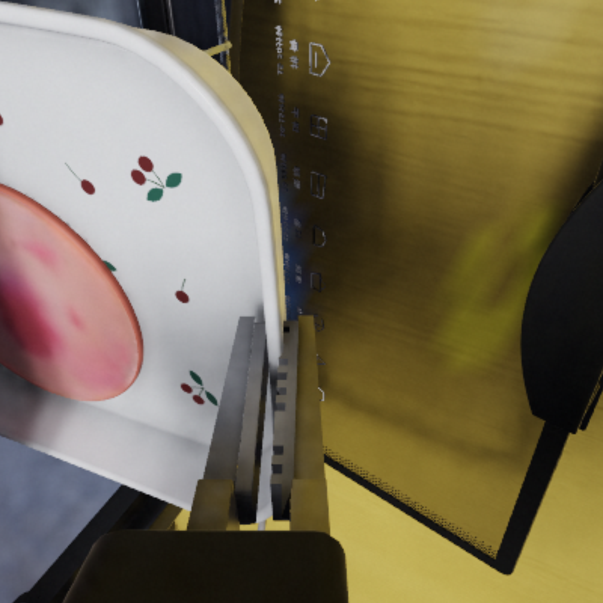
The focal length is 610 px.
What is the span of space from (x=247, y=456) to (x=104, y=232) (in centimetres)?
7.5

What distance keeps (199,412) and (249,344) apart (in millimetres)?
65

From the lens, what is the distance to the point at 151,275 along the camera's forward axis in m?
0.159

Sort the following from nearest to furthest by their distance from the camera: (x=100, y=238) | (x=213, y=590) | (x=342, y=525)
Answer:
1. (x=213, y=590)
2. (x=100, y=238)
3. (x=342, y=525)

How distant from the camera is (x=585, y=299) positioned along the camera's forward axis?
0.481 ft

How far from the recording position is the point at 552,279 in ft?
0.490

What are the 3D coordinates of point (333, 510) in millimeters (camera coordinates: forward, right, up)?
(383, 20, -130)

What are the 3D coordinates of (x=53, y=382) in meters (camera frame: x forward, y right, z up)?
(0.210, -0.084, -0.027)

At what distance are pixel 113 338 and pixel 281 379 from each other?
7.2cm

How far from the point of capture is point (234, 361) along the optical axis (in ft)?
0.425

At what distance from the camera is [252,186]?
10.3 cm

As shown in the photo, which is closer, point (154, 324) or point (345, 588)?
point (345, 588)

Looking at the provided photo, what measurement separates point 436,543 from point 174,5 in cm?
30.4

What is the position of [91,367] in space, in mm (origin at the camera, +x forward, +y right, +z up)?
(194, -66, -20)

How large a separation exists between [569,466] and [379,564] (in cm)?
17.8

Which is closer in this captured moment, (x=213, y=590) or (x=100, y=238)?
(x=213, y=590)

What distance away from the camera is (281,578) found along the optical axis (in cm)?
5.2

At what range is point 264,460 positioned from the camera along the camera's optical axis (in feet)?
0.604

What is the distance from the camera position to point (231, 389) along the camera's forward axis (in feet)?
0.406

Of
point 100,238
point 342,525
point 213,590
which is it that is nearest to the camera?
point 213,590

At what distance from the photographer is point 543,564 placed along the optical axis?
310 millimetres

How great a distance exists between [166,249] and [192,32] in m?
0.075

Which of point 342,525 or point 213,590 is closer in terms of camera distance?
point 213,590
